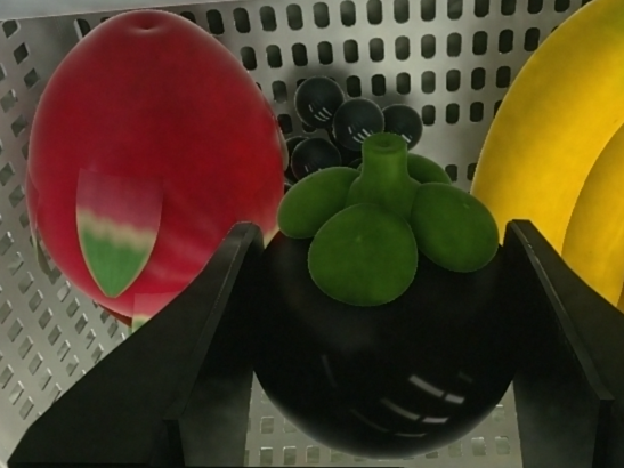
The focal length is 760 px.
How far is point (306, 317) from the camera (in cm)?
14.5
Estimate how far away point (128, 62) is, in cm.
21.8
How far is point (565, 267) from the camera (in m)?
0.154
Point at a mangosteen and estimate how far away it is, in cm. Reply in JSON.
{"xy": [396, 341], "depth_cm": 14.0}
